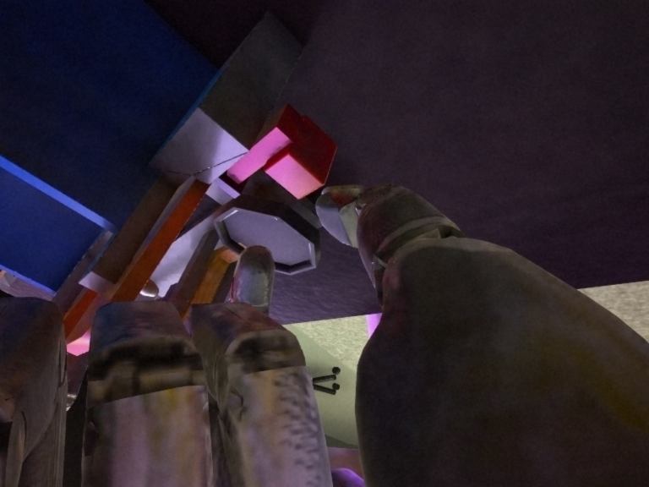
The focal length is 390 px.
Is the point at (10,480) nearer to the camera than the point at (505,131), or the other way round?

point at (10,480)

what depth is the point at (424,61) at
Use centimeters. Just the number.

19.1

Tell me the distance between the camera and the point at (565,354). Use centimeters. Just the number.

4.4

